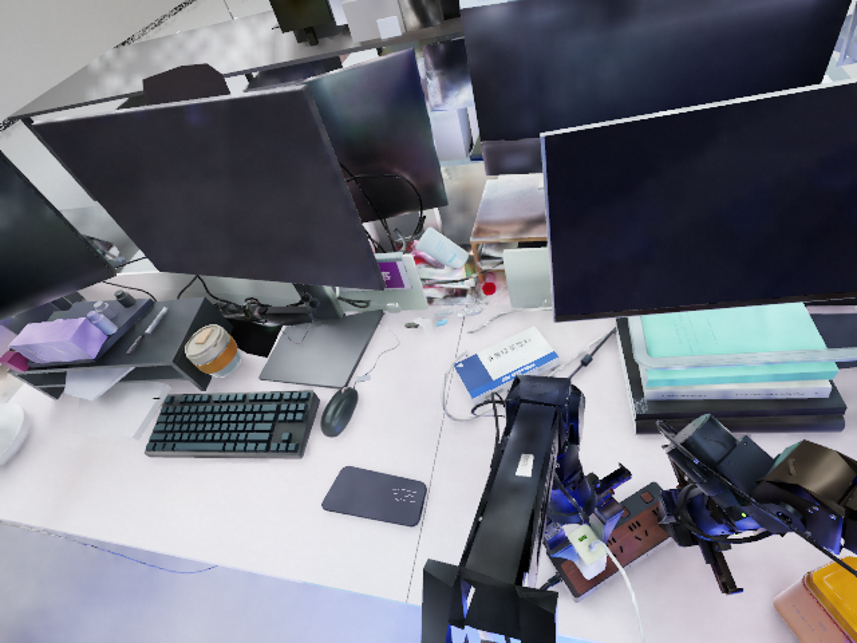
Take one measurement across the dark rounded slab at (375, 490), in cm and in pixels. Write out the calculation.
Real size: about 7.9 cm
Edge pixels: (370, 519), (379, 471)
Size in pixels = sqrt((379 - 370)^2 + (519 - 471)^2) = 49 px
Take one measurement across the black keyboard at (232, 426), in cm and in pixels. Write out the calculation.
Real size: about 13.6 cm
Edge pixels: (232, 392), (232, 457)
Size in pixels = 457 - 392 = 65 px
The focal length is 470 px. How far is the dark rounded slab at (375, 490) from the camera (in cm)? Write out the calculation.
Distance = focal length * real size / size in pixels = 470 * 7.9 / 49 = 75.8 cm
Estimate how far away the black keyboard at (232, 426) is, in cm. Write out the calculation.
Distance = focal length * real size / size in pixels = 470 * 13.6 / 65 = 98.3 cm
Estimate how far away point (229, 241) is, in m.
0.81
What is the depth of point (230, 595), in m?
1.49
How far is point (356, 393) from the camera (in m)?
0.94
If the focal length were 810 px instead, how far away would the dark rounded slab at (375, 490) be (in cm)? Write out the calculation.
Distance = focal length * real size / size in pixels = 810 * 7.9 / 49 = 130.6 cm
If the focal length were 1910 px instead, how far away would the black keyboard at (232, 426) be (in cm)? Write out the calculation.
Distance = focal length * real size / size in pixels = 1910 * 13.6 / 65 = 399.6 cm
